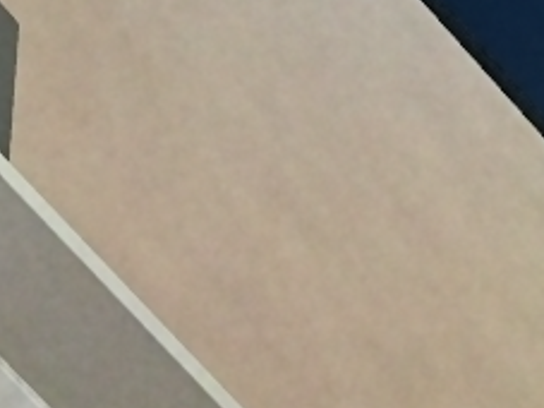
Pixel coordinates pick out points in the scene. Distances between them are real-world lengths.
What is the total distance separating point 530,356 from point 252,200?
0.083 metres

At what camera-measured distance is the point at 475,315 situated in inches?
29.05

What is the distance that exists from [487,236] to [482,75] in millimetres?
61

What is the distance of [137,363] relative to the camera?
42.6 centimetres

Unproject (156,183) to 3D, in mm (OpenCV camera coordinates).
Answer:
(-16, -3, 655)

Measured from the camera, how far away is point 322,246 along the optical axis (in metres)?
0.697

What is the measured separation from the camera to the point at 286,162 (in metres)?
0.707

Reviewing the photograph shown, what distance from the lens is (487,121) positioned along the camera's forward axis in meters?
0.808

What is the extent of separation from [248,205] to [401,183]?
0.071 meters

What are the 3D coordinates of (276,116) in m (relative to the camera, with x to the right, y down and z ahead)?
(0.001, -0.014, 0.716)

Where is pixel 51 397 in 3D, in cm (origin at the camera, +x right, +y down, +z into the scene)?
(-2.0, 1.8, 42.7)

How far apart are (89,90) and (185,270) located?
3.1cm

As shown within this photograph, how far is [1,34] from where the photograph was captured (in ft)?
1.529

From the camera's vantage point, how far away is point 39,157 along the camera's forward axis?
0.624 m

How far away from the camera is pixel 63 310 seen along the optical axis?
424 mm

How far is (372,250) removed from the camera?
715 millimetres
